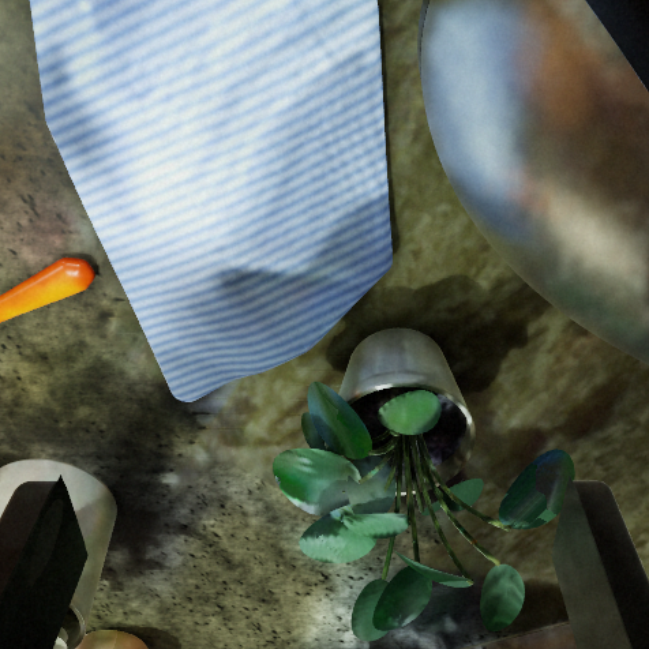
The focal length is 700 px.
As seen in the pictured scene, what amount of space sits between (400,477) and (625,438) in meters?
0.186

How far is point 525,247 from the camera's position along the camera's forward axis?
198 millimetres

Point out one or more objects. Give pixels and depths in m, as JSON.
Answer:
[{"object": "light blue cloth", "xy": [246, 162], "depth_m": 0.331}, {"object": "small green potted plant", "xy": [401, 417], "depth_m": 0.357}]

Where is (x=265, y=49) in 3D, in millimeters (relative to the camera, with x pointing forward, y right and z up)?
(301, -26, 119)

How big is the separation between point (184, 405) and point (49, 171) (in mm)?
171

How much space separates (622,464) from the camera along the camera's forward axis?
484 mm

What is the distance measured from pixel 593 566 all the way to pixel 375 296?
299 mm

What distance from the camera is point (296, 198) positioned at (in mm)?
345

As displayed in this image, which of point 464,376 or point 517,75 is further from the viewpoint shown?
point 464,376

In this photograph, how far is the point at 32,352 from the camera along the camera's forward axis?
435 millimetres

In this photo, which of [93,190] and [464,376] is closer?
[93,190]

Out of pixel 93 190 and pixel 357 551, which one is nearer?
pixel 93 190

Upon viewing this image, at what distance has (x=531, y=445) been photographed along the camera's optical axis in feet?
1.557

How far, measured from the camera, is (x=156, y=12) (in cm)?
29.3

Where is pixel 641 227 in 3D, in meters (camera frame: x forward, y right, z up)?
(0.151, 0.070, 0.021)

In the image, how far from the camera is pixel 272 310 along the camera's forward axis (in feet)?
1.248

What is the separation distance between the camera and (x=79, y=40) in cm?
30.4
